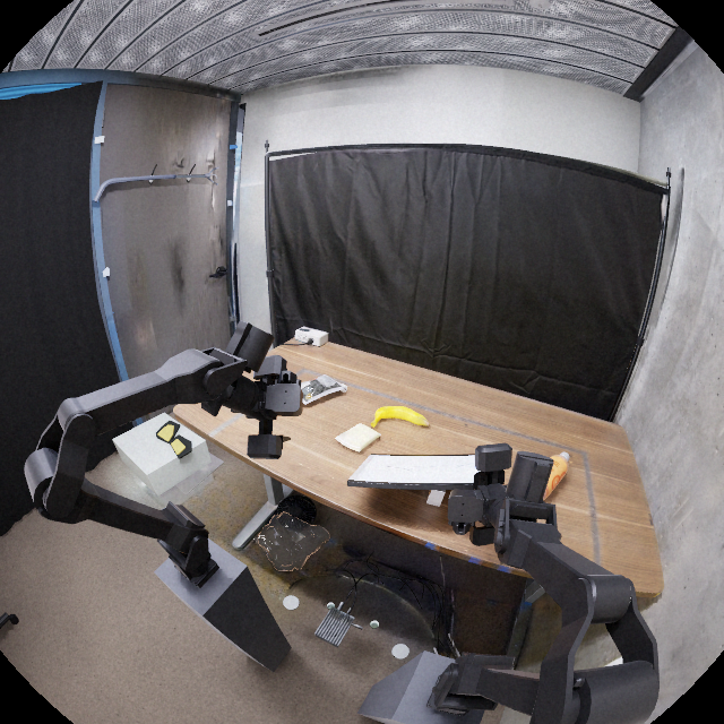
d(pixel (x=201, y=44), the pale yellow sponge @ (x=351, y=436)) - 78.4 in
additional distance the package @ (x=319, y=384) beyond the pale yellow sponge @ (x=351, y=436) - 6.5 in
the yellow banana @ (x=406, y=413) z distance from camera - 36.9 in
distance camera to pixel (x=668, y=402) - 26.7 in
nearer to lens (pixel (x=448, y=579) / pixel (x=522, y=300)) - pixel (x=522, y=300)
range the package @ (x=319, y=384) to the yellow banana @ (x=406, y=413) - 11.4 in
